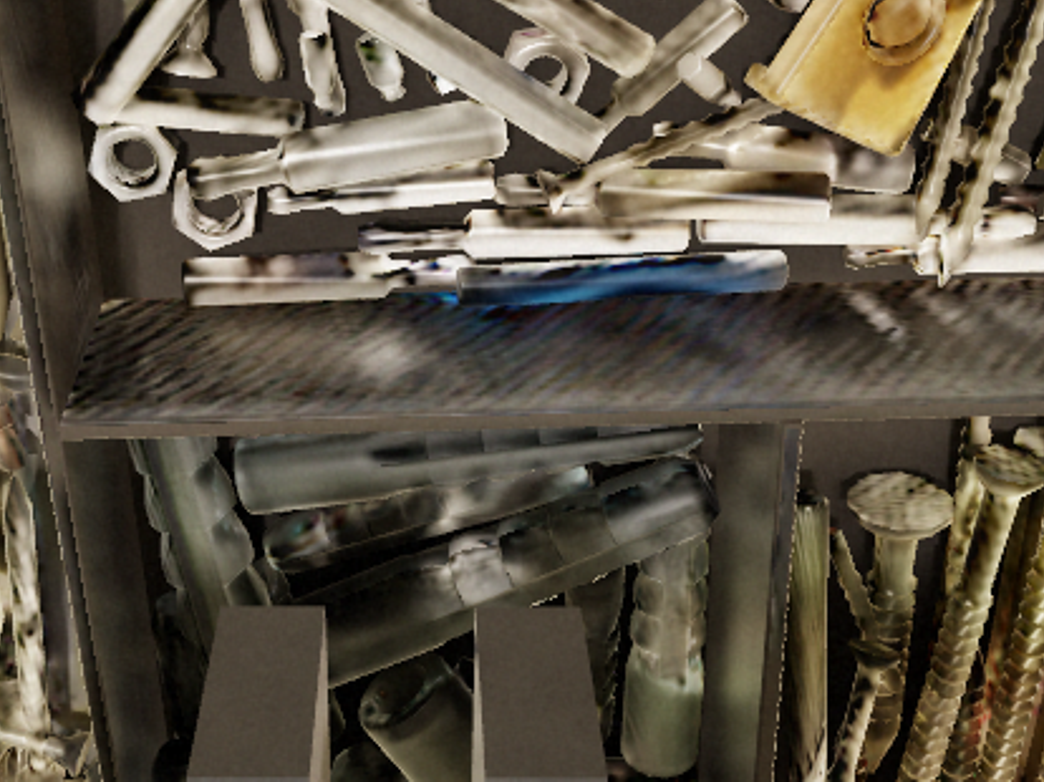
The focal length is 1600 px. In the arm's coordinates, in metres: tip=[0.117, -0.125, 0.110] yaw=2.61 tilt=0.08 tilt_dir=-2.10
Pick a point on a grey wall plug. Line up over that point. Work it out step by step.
Grey wall plug: at (621, 520)
Where the gripper would land: (406, 488)
Gap right in the image ≈ 0.019 m
Gap up in the image ≈ -0.003 m
Image right, in the arm's axes = (cos(yaw), sin(yaw)) = (cos(2.61), sin(2.61)) = (-0.862, 0.507)
Image up, in the arm's axes = (-sin(yaw), cos(yaw)) = (-0.507, -0.862)
Move = gap right · image right + gap up · image up = 0.019 · (-0.862, 0.507) + (-0.003) · (-0.507, -0.862) = (-0.015, 0.012) m
Goal = tip + move = (0.117, -0.125) + (-0.015, 0.012) = (0.102, -0.113) m
Distance to move = √((-0.015)² + 0.012²) = 0.019 m
Already lined up (within 0.02 m)? 0.019 < 0.02, so yes
